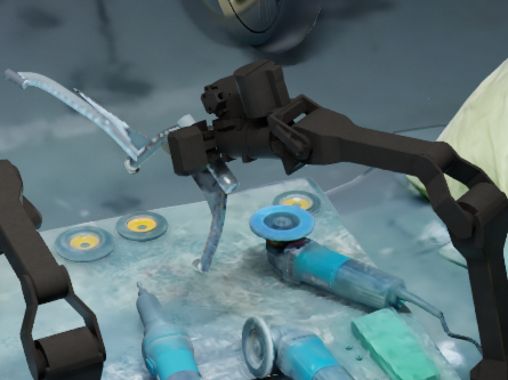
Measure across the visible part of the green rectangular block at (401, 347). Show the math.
Actual size ≈ 7.6 cm
Edge pixels: (377, 367), (416, 336)
Size in pixels = √((416 - 377)² + (367 - 336)²) = 50 px
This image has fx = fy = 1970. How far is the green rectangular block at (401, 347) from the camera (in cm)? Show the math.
Distance = focal length · actual size / size in pixels = 1970 · 7.6 / 50 = 299.4 cm
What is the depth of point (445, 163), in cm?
248.7
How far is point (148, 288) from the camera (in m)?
3.044
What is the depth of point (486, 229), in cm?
247.1
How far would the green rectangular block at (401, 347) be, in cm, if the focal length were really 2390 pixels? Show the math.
Distance = focal length · actual size / size in pixels = 2390 · 7.6 / 50 = 363.3 cm
